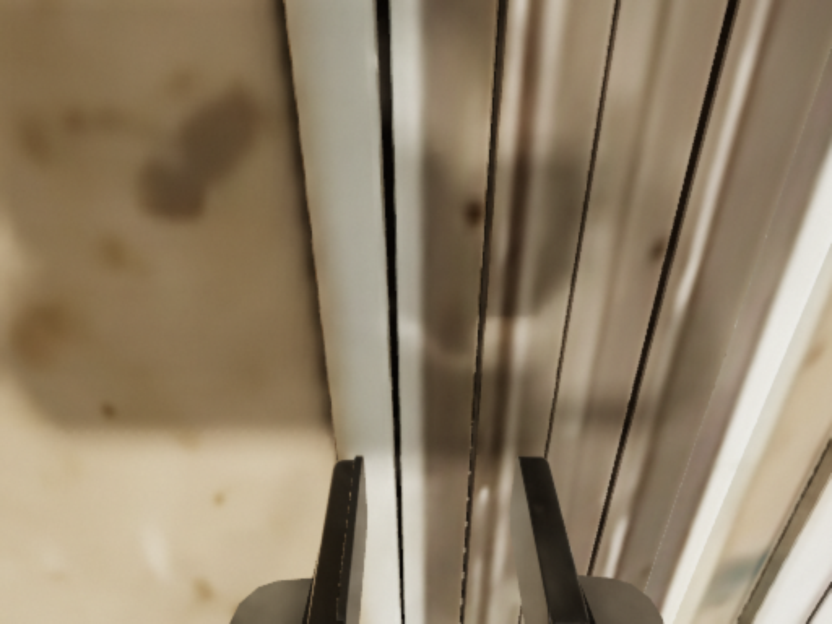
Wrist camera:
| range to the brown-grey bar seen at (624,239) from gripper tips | 75mm |
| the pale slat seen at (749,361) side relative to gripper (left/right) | right |
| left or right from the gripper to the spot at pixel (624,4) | right |
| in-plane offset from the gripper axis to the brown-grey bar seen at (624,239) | right: 47mm; up: 39mm |
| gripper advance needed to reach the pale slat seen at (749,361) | 46mm |
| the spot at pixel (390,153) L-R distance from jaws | left: 11mm |
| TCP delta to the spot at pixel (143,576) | left: 115mm; down: 113mm; forward: 55mm |
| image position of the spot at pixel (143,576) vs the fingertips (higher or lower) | lower |
